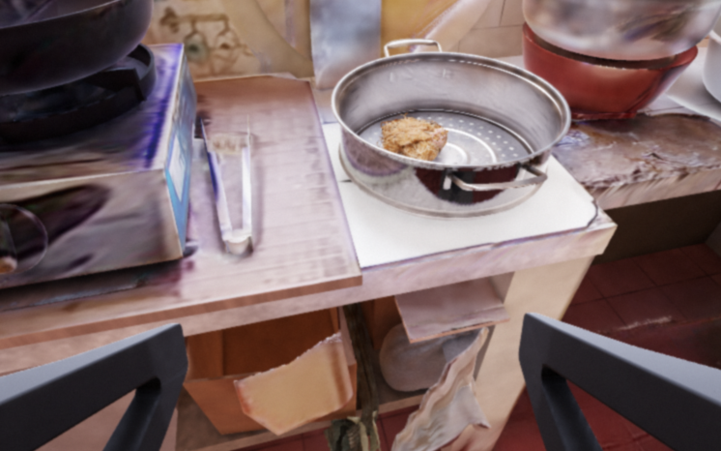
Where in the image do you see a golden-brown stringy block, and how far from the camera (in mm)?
(394,138), 600 mm

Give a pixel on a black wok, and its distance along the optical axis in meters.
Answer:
(6, 1), 0.543 meters

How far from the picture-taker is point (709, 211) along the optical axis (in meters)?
1.43

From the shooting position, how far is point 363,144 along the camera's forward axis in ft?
1.64

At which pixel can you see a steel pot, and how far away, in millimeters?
(634, 9), 555 millimeters

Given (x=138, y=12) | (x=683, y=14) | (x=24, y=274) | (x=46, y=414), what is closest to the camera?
(x=46, y=414)

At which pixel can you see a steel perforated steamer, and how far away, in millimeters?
[455, 91], 694 millimeters

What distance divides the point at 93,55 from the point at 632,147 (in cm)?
69.4

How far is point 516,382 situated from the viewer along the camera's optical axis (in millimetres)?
796

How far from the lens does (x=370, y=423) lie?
677mm

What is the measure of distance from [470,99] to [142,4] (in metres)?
0.47

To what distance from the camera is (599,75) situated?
630 mm

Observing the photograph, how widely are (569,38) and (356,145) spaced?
364mm

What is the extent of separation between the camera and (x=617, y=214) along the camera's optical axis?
4.326 ft

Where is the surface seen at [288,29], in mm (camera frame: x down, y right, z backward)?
(-321, -117, -718)

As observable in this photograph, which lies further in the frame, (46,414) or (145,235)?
(145,235)

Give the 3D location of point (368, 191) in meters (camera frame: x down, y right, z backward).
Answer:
(-0.043, 0.011, -0.537)

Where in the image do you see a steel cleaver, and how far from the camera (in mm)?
(346, 15), 706 mm

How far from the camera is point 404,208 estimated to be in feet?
1.69

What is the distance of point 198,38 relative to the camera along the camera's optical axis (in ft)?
2.38

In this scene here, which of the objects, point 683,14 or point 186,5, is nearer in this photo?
point 683,14

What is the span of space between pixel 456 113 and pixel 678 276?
1.23 metres
